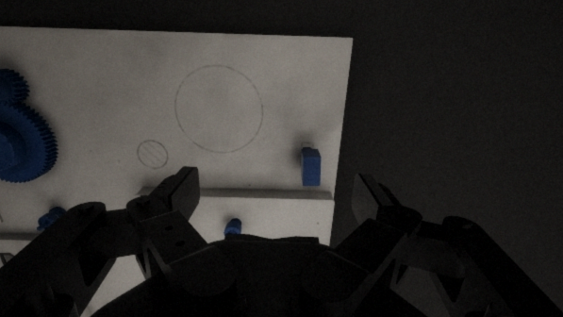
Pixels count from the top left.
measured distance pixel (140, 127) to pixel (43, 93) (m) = 0.07
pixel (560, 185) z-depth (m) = 0.23
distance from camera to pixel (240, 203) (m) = 0.21
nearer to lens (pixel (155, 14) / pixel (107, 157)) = pixel (155, 14)
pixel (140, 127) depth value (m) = 0.20
